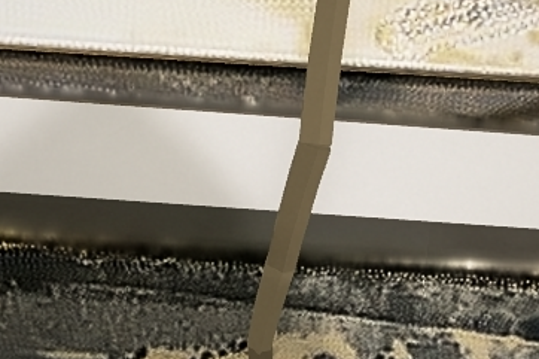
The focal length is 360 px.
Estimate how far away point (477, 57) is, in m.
0.119
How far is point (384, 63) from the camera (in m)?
0.119
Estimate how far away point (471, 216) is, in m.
0.114
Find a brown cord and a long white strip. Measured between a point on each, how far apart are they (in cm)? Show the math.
Brown cord: at (300, 179), depth ≈ 9.4 cm
Long white strip: at (109, 145), depth ≈ 11.1 cm
Difference in the image plane ≈ 5.8 cm
Depth difference = 11.1 − 9.4 = 1.7 cm
Total distance = √(difference in the image plane² + depth difference²) = √(5.8² + 1.7²) = 6.0 cm
